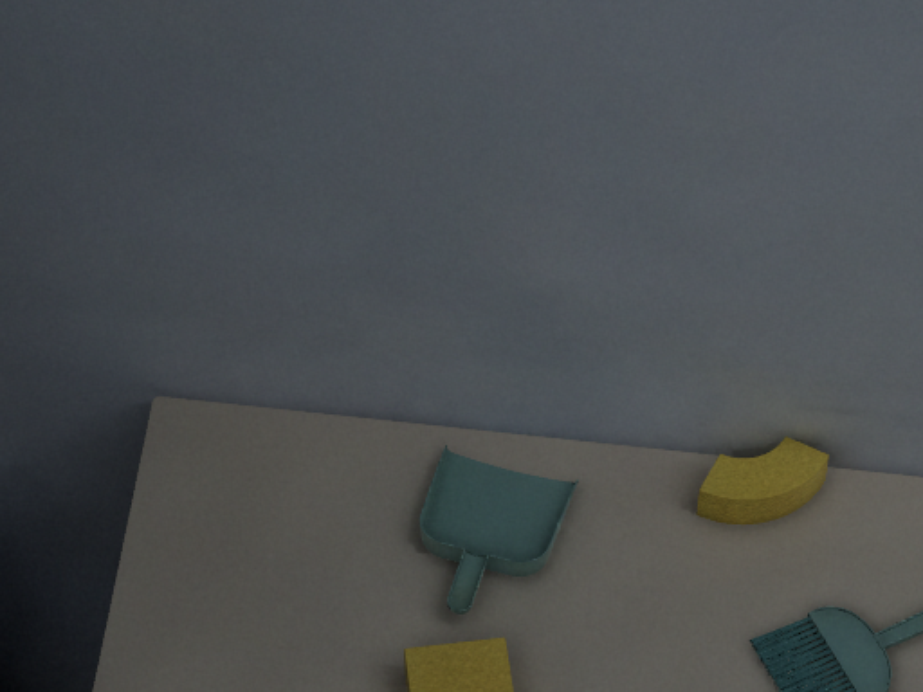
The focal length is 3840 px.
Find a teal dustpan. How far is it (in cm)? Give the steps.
Pixel: (467, 505)
Endpoints: (420, 514), (547, 557)
Size in pixels = √((547 - 420)² + (557 - 514)²) = 134 px
Physical size ≈ 14.0 cm
Depth = focal length · physical size / size in pixels = 3840 · 14.0 / 134 = 401.2 cm
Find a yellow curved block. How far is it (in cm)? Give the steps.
Pixel: (752, 483)
Endpoints: (697, 500), (827, 465)
Size in pixels = √((827 - 697)² + (500 - 465)²) = 135 px
Physical size ≈ 13.6 cm
Depth = focal length · physical size / size in pixels = 3840 · 13.6 / 135 = 386.8 cm
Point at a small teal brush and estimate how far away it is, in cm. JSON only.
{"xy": [855, 647], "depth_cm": 379.0}
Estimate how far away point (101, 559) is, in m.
4.215
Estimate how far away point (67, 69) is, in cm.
349.2
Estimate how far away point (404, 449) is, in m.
3.905
